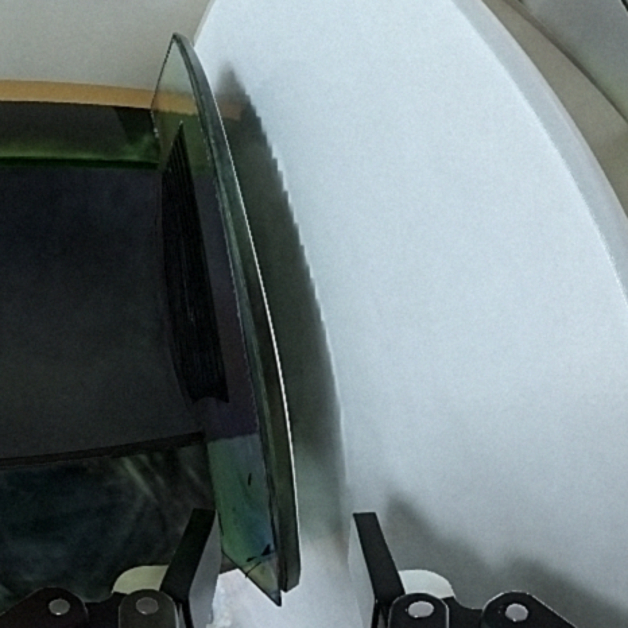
where's pixel <345, 425> from the tool tip, lateral vertical and depth
Give it in mm.
It needs 22 mm right, 20 mm up and 42 mm forward.
lateral delta fingertips to pixel <258, 18>
Give it in mm.
Around 18 mm left.
Please estimate how far pixel <258, 18> lies ahead of the gripper tips along its pointing axis. Give it in mm.
Estimated 111 mm.
Teleop question: on the wrist feed, do I drive up or down to aim at pixel <258, 18>?
In the picture, up.
